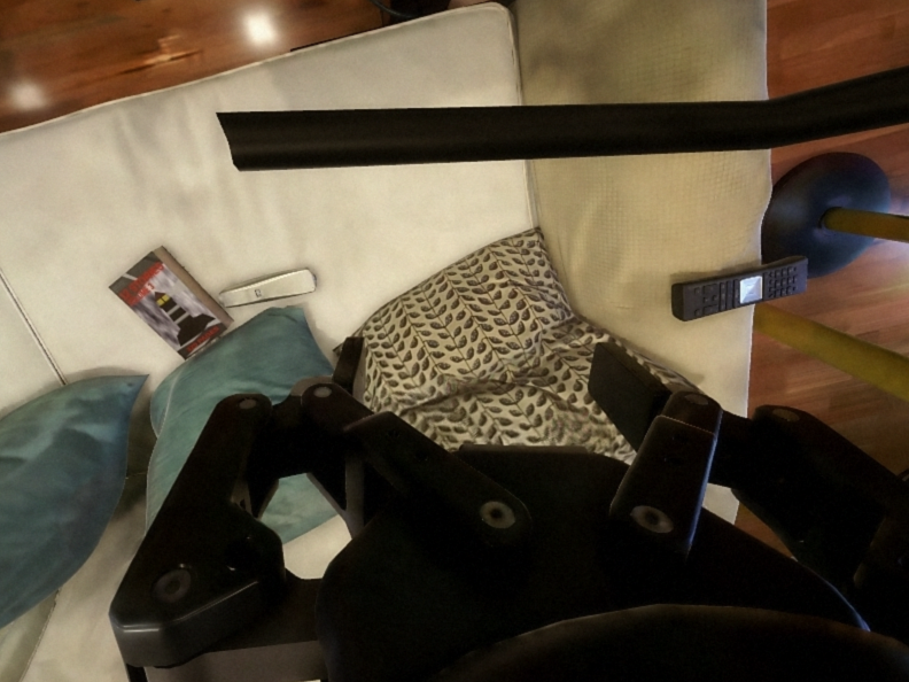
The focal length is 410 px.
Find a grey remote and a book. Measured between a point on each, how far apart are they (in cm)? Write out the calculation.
Grey remote: pixel (226, 297), depth ≈ 69.4 cm
Book: pixel (152, 284), depth ≈ 67.0 cm
Offset across the image ≈ 11.4 cm
Depth offset = 69.4 − 67.0 = 2.4 cm
Distance = √(offset across the image² + depth offset²) = √(11.4² + 2.4²) = 11.6 cm
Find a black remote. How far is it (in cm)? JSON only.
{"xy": [724, 293], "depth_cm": 50.8}
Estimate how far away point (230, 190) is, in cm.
65.0
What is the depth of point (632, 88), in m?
0.489
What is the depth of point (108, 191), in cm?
64.4
